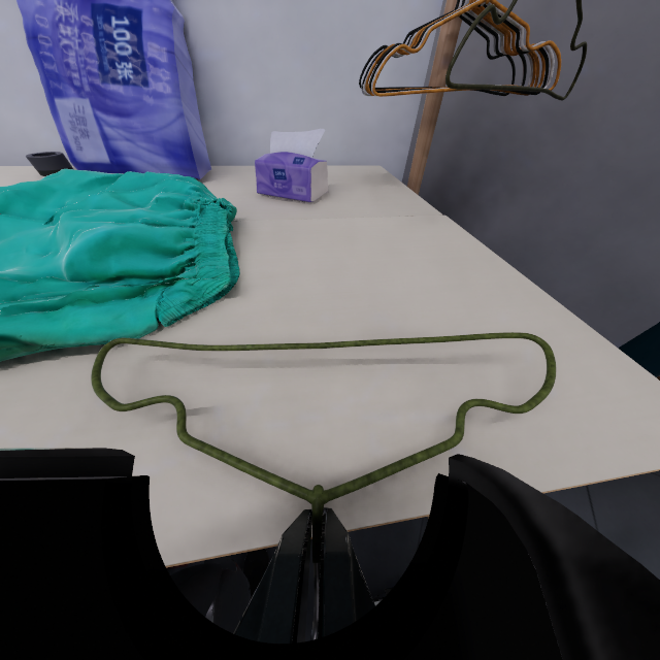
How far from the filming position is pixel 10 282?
0.183 meters

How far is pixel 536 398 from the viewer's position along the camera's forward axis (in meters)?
0.120

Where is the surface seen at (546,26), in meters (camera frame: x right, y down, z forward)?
(0.417, -0.586, 0.423)

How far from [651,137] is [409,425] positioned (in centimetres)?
78.2

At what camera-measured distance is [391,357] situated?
183mm

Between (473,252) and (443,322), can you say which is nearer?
(443,322)

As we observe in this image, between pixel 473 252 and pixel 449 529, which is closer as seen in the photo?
pixel 449 529

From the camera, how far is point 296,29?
1.544ft

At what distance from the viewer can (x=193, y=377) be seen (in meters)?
0.166

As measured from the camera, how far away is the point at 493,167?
577 millimetres

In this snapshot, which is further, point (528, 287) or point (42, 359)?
point (528, 287)

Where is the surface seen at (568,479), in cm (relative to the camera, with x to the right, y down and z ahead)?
(13.9, 8.7, 12.8)

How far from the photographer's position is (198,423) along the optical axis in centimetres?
14.3

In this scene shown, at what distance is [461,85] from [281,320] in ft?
1.027

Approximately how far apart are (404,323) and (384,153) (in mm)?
687

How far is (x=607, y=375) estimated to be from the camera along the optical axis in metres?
0.176

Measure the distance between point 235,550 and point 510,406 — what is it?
0.157m
